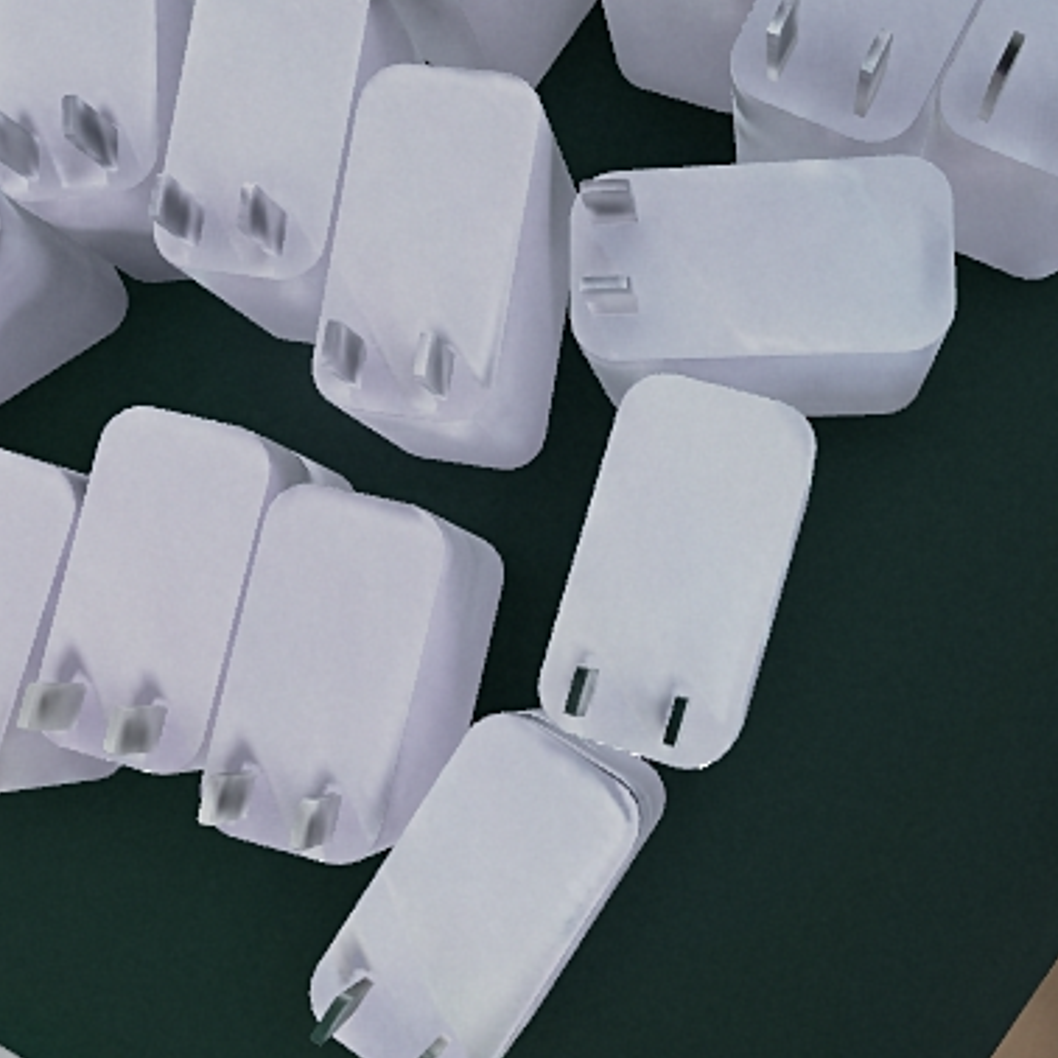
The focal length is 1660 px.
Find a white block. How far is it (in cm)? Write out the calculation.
Pixel: (827, 261)
Edges: (571, 285), (953, 285)
Size in pixels = 953 - 571 = 382 px
True size ~ 5.1 cm
Depth = focal length * true size / size in pixels = 1660 * 5.1 / 382 = 22.2 cm
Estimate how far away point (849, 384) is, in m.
0.24
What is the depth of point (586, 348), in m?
0.23
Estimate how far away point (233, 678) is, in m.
0.23
